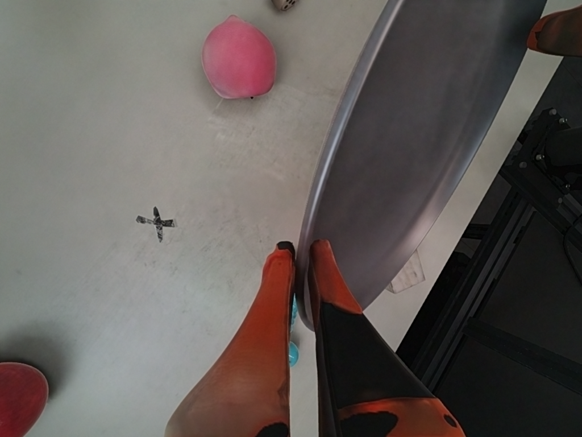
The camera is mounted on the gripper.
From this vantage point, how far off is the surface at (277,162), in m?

0.336 meters

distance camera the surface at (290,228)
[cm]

34.3 centimeters

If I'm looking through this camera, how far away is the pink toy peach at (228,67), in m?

0.251 meters

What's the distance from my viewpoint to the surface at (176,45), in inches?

12.0 inches

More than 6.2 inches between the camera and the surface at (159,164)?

yep

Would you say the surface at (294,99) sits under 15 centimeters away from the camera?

nope

